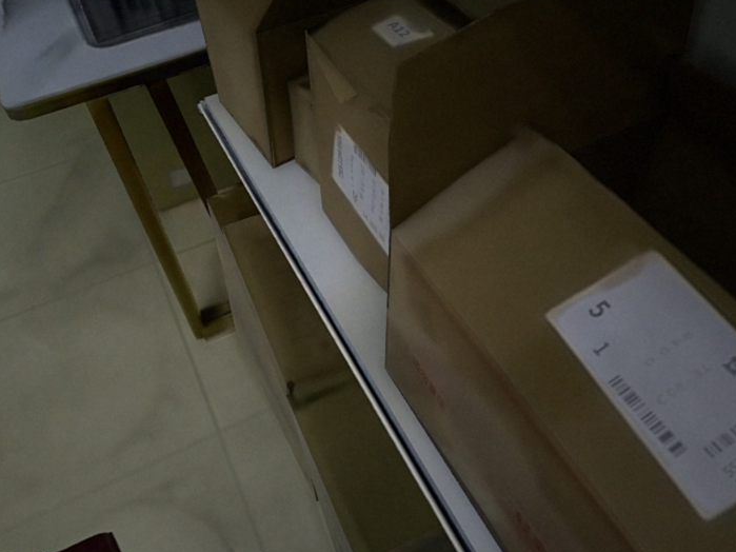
### Tell me how far into the scene the spot at (575,118) sits, measured from the camera. Use centimeters.
About 47.2 cm.

### Tell me how far into the scene the spot at (561,263) sits, measured from the camera. Use centimeters.
About 40.3 cm.

### Tell me how far into the scene the spot at (658,55) sits, measured from the camera. Use centimeters.
About 46.9 cm.

